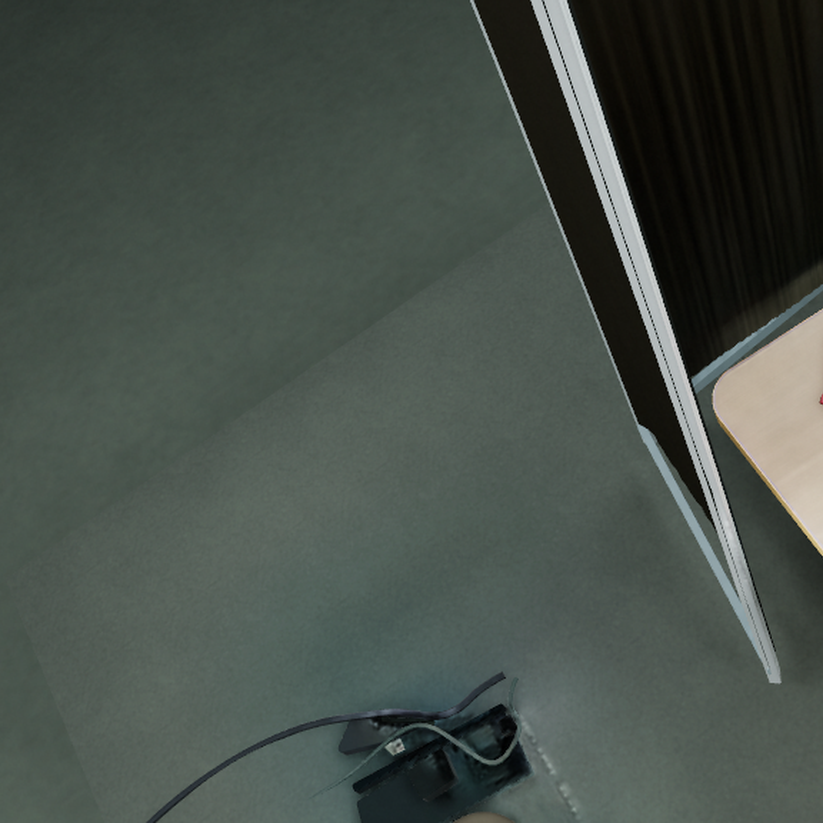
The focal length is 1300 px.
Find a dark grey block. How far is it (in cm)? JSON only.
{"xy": [377, 733], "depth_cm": 226.5}
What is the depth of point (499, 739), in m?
2.207
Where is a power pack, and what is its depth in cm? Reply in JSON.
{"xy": [439, 763], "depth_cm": 218.0}
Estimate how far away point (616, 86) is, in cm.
168.6
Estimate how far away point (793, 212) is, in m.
2.111
